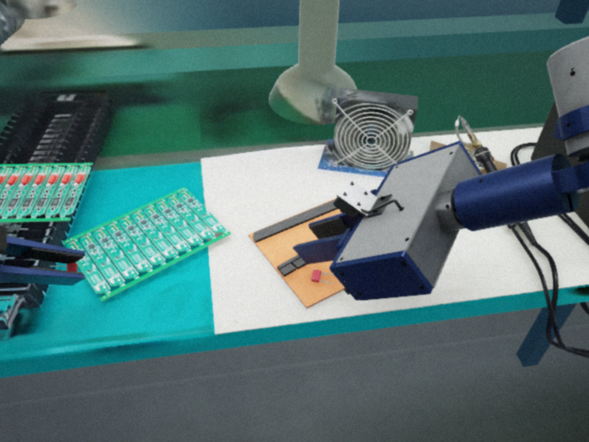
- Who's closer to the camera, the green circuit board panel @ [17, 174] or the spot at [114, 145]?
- In this photo, of the green circuit board panel @ [17, 174] and the spot at [114, 145], the one closer to the camera is the green circuit board panel @ [17, 174].
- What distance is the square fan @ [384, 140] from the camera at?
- The square fan @ [384, 140] has a depth from the camera of 0.711m.
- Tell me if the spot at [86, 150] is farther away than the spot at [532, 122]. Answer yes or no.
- no
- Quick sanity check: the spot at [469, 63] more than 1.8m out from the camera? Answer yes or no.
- no
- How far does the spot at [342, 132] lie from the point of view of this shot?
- The depth of the spot at [342, 132] is 0.716m.
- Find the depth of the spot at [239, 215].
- The z-distance from the camera to the spot at [239, 215] is 0.661m.
